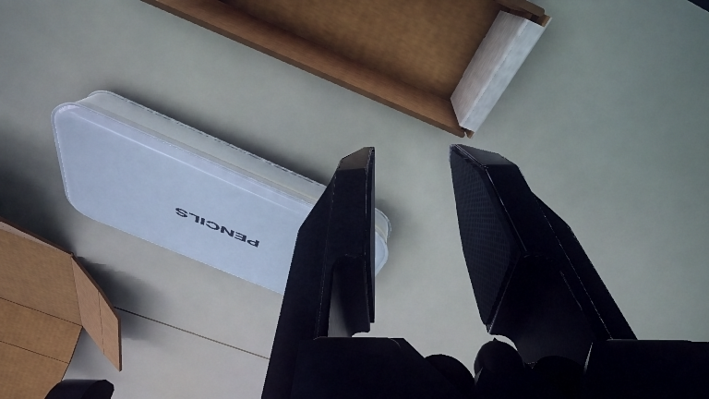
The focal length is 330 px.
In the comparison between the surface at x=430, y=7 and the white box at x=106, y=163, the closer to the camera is the surface at x=430, y=7.
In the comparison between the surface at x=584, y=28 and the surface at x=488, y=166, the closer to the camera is the surface at x=488, y=166.
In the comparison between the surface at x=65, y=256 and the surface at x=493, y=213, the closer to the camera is the surface at x=493, y=213.
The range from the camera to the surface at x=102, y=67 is 188 millimetres.
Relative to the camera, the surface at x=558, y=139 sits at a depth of 175 millimetres.
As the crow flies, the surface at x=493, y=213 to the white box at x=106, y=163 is 209 millimetres.
